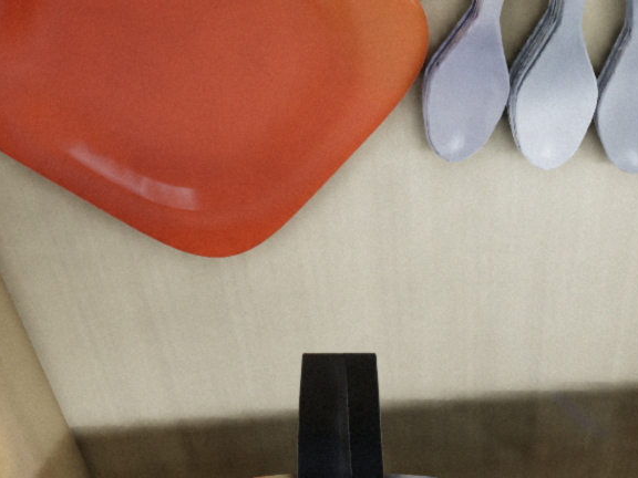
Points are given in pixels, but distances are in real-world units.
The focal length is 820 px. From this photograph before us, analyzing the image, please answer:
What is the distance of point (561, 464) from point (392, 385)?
12.2 cm

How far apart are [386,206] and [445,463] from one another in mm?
186

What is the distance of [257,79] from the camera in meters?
0.326

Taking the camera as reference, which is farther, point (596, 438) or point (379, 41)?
point (596, 438)

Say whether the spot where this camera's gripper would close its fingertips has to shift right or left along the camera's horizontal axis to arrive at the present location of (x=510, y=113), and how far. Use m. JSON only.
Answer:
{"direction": "right", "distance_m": 0.071}

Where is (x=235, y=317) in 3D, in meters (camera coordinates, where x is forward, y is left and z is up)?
(0.406, 0.041, -0.038)

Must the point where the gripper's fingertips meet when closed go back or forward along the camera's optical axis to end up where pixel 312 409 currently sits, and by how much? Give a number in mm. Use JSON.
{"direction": "back", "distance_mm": 20}

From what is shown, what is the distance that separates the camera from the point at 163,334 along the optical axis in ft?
1.353

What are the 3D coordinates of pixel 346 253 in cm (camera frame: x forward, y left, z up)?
(38.2, -1.3, -0.7)

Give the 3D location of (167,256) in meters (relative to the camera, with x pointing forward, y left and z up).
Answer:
(0.383, 0.070, -0.008)

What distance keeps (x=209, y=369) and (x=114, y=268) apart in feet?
0.255

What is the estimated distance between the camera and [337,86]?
324 millimetres

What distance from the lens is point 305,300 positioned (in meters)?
0.399

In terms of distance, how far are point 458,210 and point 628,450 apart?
0.204m

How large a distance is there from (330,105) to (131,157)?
0.087 meters

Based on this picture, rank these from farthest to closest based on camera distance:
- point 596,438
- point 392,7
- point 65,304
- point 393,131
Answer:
point 596,438
point 65,304
point 393,131
point 392,7

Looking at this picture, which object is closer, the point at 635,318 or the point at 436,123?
the point at 436,123

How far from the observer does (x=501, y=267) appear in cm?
38.8

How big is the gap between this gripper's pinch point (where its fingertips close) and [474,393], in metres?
0.319

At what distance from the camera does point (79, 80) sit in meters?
0.326

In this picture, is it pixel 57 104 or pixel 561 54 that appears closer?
pixel 561 54

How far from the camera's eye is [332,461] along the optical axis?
0.106m

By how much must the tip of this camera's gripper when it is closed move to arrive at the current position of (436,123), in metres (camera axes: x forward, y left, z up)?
(0.185, -0.043, 0.072)

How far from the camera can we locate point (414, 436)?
0.460 meters

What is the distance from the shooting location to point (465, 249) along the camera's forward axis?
381 mm

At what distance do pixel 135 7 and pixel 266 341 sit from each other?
0.180 m

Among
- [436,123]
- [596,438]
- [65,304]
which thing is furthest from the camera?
[596,438]
